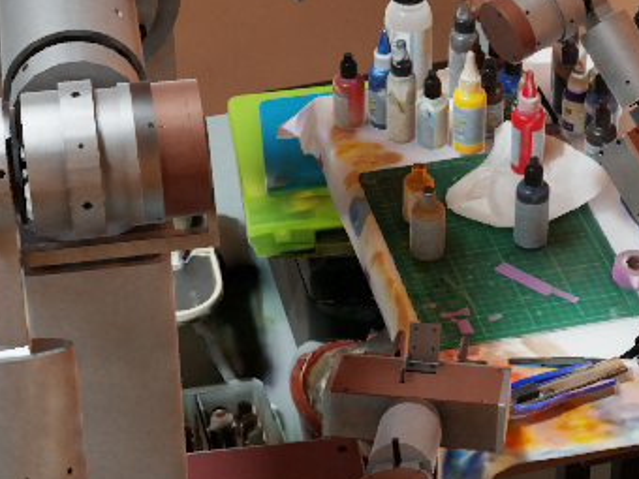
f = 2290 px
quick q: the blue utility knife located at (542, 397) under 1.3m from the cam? Nope.
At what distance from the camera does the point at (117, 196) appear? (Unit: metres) Approx. 1.52m.
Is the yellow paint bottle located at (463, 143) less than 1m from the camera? Nope.
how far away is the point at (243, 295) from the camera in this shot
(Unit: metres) Approx. 3.38m.
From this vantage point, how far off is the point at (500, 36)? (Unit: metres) Approx. 2.14m.
